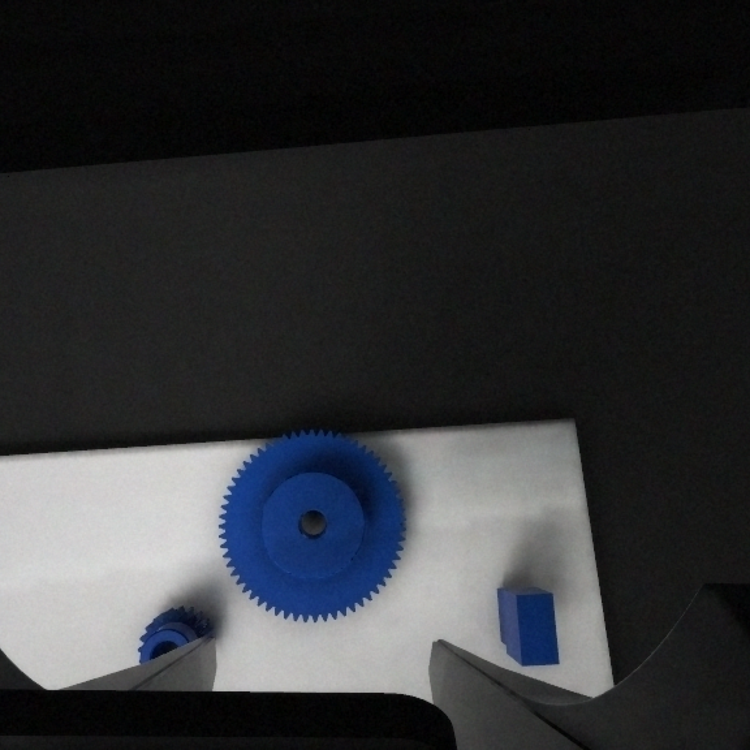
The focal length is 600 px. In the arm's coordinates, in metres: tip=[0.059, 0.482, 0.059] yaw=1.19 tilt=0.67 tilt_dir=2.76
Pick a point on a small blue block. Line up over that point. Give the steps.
Small blue block: pixel (527, 624)
Spot straight below the gripper: (323, 619)
Error right in the picture: about 0.063 m
Error up in the picture: about 0.002 m
Picture right, in the arm's axes = (cos(yaw), sin(yaw)) = (cos(1.19), sin(1.19)) = (0.372, 0.928)
Picture up, in the arm's axes = (-sin(yaw), cos(yaw)) = (-0.928, 0.372)
Move = error right * picture right + error up * picture up = 0.063 * (0.372, 0.928) + 0.002 * (-0.928, 0.372) = (0.022, 0.059) m
Goal = tip + move = (0.059, 0.482) + (0.022, 0.059) = (0.081, 0.541) m
Distance to move = sqrt(0.022^2 + 0.059^2) = 0.063 m
Lined up already (within 0.02 m)? 0.063 >= 0.02, so no
